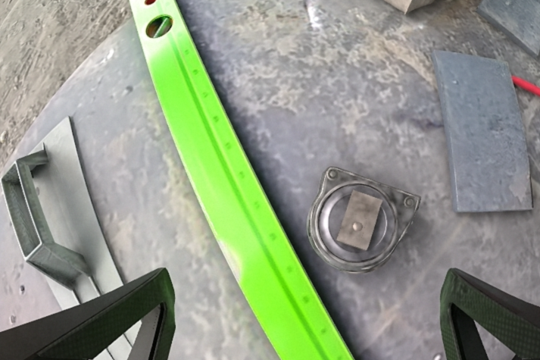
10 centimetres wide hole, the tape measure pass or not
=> Yes.
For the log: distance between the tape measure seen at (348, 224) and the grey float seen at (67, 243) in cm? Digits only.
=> 25.7
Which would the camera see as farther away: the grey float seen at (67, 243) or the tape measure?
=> grey float
